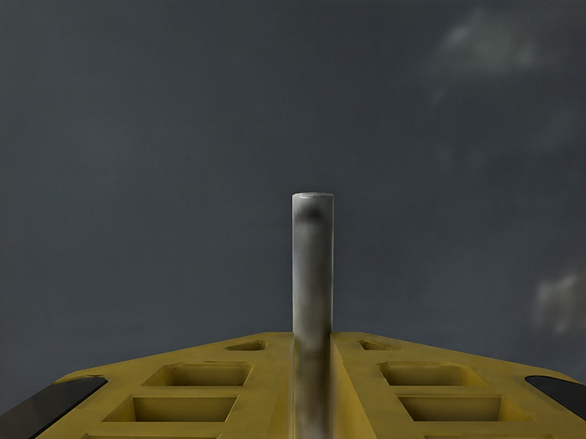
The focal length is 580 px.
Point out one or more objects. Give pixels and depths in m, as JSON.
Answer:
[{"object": "grey metal rod", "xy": [319, 300], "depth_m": 0.087}]

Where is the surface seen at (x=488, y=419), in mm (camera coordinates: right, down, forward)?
(20, 21, 61)

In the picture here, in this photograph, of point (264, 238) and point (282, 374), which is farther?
point (264, 238)

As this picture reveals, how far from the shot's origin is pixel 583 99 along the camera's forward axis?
0.143 meters

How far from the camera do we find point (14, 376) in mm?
145

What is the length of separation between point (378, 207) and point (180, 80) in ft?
0.186

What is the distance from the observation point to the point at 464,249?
14.8 cm

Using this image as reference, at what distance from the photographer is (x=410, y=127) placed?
0.141 meters

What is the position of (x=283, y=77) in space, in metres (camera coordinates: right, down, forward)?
(-0.002, -0.033, 0.137)

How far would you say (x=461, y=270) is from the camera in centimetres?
14.9

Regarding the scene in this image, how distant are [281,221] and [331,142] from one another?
2.3 centimetres

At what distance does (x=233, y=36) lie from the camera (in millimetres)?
134

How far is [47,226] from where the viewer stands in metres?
0.139

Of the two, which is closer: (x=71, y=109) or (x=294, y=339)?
(x=294, y=339)

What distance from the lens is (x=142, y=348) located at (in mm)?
147

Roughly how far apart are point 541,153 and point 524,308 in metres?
0.041

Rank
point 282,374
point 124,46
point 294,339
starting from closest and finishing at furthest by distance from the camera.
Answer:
point 282,374
point 294,339
point 124,46
